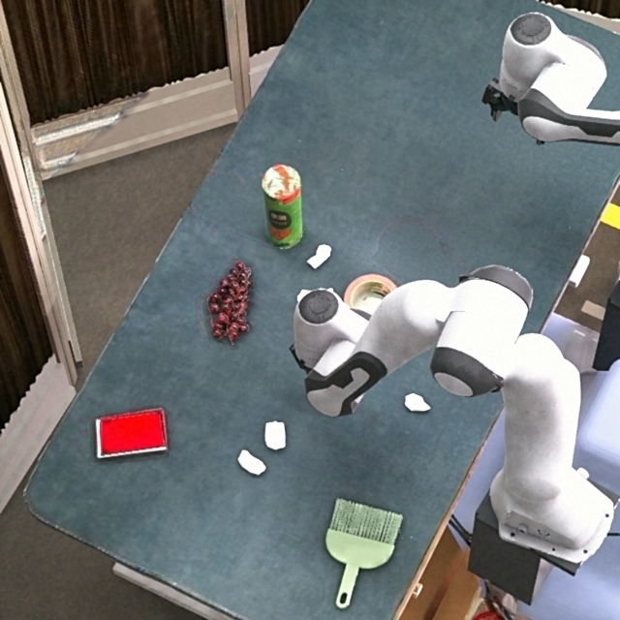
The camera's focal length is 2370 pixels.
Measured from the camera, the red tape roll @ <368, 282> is 4.4 metres away.
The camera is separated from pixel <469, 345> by 3.7 metres.
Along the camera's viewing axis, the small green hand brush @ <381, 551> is 4.2 metres out.
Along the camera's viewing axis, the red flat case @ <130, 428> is 4.4 metres out.
